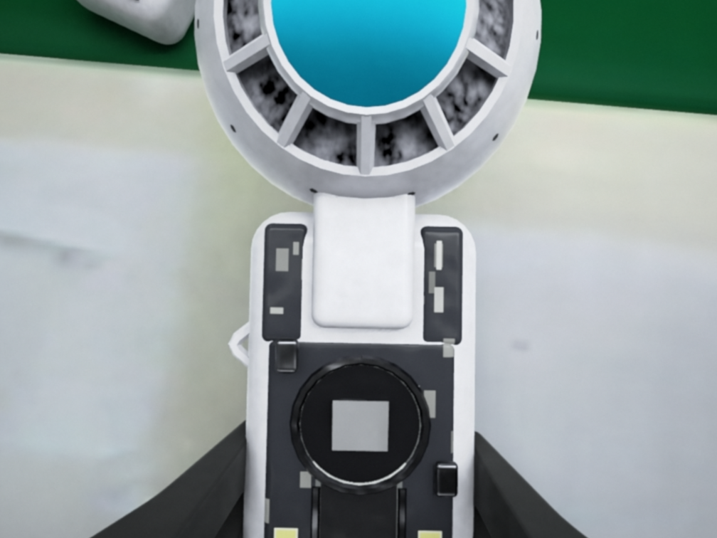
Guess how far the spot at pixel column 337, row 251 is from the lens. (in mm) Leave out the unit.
86

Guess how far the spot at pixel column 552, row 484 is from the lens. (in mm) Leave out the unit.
147

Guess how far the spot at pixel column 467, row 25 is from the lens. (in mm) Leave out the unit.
68

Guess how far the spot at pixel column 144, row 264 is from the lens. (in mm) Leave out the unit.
159

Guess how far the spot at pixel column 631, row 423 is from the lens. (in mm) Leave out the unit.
149

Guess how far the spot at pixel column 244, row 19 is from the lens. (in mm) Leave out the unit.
75

